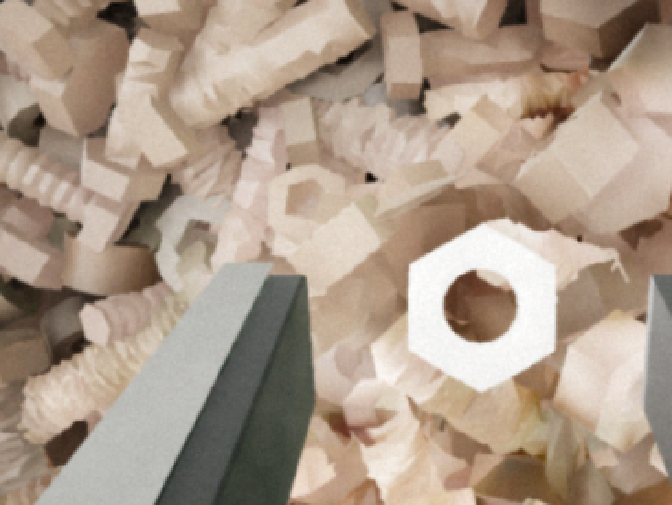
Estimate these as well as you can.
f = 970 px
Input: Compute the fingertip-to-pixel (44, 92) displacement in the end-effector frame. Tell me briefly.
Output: Pixel (44, 92) is 5.1 centimeters left, 1.3 centimeters up and 4.0 centimeters forward.
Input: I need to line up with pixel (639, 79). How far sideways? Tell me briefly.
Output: Close to 1.7 centimeters right.
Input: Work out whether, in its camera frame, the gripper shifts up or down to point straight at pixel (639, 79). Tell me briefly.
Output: Shift up.
